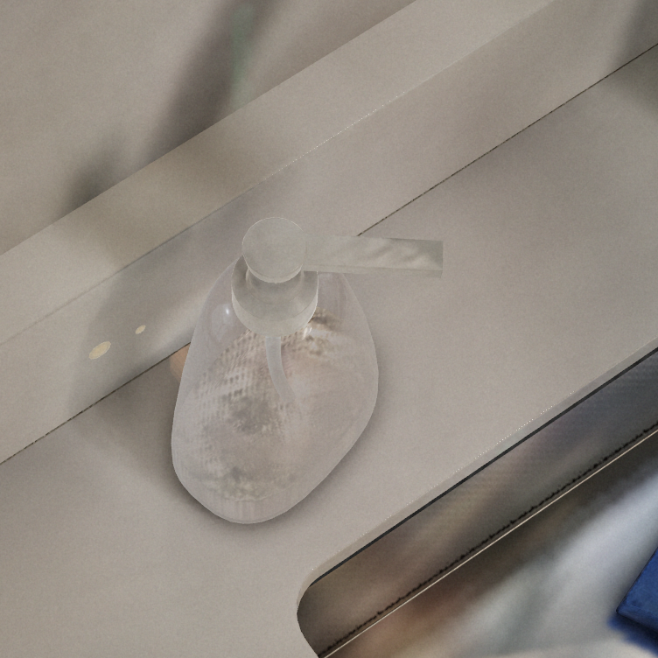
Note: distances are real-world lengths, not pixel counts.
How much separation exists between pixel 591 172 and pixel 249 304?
0.23 meters

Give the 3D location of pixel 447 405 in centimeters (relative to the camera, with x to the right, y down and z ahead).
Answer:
(4.4, 2.9, 78.7)

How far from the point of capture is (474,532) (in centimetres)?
89.3

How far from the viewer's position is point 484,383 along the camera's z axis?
0.79 meters

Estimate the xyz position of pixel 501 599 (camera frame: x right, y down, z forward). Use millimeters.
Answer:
(76, 119, 928)

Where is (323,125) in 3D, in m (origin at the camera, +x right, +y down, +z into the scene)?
(-0.002, -0.069, 0.715)

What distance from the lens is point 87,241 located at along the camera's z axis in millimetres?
698

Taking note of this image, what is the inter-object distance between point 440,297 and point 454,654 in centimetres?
19.4

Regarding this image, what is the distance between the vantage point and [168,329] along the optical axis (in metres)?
0.77

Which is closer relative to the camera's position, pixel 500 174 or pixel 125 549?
pixel 125 549

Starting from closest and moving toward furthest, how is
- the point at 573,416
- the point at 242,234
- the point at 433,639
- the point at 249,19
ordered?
1. the point at 249,19
2. the point at 242,234
3. the point at 573,416
4. the point at 433,639

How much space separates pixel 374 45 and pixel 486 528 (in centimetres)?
25.8

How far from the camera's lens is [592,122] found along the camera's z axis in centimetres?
83.1

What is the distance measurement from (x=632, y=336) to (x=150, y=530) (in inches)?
7.73

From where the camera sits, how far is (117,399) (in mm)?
785

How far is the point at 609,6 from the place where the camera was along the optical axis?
0.78m

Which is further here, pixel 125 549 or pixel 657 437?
pixel 657 437

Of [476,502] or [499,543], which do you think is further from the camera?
[499,543]

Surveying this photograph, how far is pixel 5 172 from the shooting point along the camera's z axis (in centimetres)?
64.9

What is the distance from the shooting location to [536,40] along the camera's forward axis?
2.485 feet

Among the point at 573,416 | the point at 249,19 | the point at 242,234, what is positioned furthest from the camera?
the point at 573,416

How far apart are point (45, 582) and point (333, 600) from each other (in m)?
0.12
